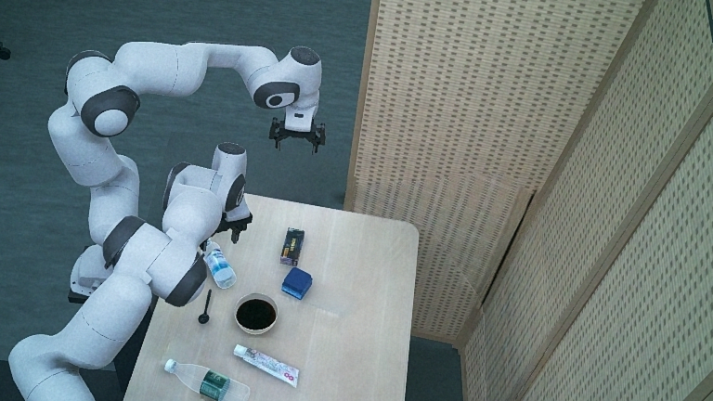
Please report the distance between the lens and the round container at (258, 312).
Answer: I'd say 2.09 m.
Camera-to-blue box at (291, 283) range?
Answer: That's 2.15 m.
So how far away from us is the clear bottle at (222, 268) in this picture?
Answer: Depth: 2.14 m.
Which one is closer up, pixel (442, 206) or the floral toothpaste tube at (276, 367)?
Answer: It's the floral toothpaste tube at (276, 367).
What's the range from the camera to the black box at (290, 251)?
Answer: Depth: 2.24 m.
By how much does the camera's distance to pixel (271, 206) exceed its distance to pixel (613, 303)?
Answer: Pixel (271, 206) is 0.81 m farther back.
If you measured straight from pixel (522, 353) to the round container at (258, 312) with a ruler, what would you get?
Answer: ~0.75 m
